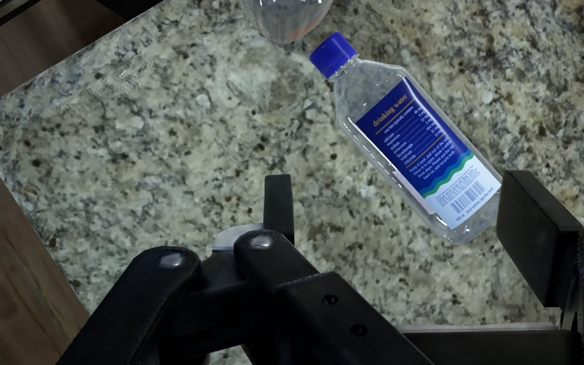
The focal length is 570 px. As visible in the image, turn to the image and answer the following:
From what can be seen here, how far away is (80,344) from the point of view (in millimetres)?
92

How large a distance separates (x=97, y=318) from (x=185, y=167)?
0.375 metres

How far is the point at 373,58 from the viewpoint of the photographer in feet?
1.513

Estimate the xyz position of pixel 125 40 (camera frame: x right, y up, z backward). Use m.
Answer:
(-0.133, 0.113, -0.456)

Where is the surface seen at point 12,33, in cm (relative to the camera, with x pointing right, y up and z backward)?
(-62.8, 33.6, -128.5)

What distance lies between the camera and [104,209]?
46.9 cm

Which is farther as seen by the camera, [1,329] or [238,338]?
[1,329]

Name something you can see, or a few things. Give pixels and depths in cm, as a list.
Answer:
- water bottle (401, 121): 40.1 cm

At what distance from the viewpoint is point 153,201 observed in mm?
469

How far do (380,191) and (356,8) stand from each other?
14.8cm

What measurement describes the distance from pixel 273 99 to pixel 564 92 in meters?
0.238

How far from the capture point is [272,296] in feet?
0.336

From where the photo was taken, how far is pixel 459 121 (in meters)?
0.467

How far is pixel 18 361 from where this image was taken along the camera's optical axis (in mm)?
1359

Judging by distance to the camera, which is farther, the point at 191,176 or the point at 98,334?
the point at 191,176

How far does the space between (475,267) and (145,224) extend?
27.7cm

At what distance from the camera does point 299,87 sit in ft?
1.517
